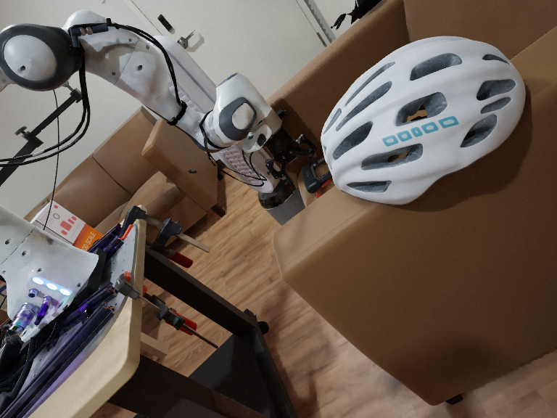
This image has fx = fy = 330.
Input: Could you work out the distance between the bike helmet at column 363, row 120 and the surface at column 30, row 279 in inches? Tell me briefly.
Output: approx 27.4 inches
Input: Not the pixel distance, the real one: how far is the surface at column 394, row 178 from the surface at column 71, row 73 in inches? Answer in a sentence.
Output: That's roughly 22.9 inches.
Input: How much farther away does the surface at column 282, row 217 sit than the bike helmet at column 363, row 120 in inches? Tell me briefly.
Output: Around 44.3 inches, I think.
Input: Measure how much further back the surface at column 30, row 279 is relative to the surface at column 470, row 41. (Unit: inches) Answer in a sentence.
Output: It's 11.7 inches deeper.
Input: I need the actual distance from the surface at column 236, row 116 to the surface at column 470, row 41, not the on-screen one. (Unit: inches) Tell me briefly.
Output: ~20.5 inches
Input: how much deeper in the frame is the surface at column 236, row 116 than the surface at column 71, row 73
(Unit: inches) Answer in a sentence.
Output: My estimate is 7.5 inches.
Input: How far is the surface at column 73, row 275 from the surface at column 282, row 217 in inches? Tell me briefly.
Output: Roughly 36.4 inches in a straight line.
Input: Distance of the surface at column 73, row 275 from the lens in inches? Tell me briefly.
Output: Close to 27.6 inches.
